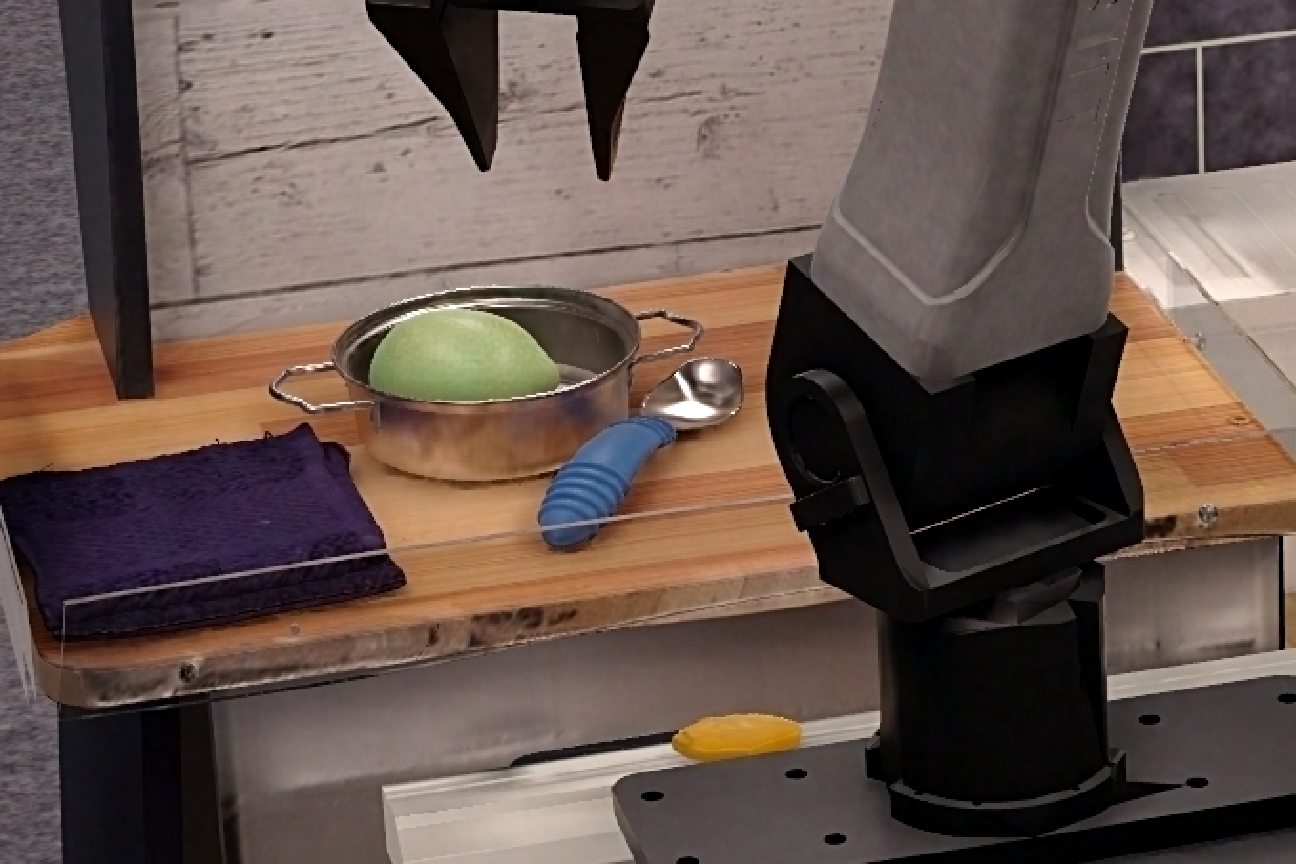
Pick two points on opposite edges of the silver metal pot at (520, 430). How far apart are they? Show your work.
Actual size ≈ 11.6 cm
Opposite edges: (273, 382), (633, 382)
Apparent size = 633 - 273 = 360 px
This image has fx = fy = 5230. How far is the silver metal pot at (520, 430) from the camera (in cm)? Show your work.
Depth = focal length * actual size / apparent size = 5230 * 11.6 / 360 = 168.5 cm
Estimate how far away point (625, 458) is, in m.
1.633
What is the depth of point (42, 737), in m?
2.882
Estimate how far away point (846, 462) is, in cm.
135.2
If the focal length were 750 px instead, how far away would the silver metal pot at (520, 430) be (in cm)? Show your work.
Depth = focal length * actual size / apparent size = 750 * 11.6 / 360 = 24.2 cm
